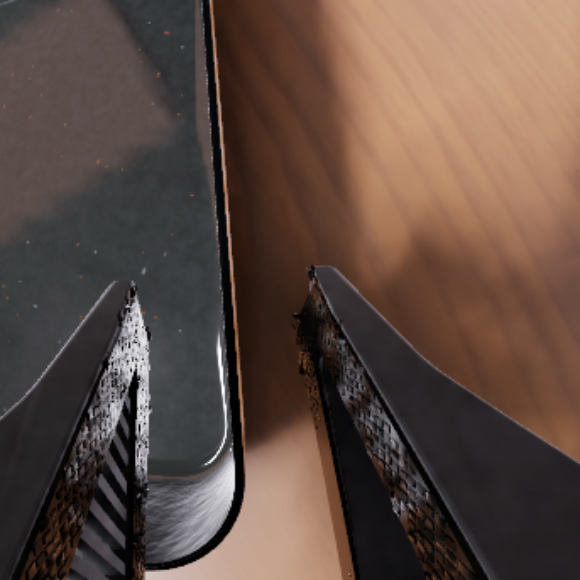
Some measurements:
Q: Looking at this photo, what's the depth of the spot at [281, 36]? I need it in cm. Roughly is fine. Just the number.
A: 14
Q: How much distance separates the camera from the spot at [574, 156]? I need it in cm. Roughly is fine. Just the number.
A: 13
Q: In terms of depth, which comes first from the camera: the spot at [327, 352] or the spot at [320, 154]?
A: spot at [327, 352]
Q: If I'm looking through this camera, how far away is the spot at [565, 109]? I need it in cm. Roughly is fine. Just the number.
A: 13
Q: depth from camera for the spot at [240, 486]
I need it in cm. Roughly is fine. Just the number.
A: 9
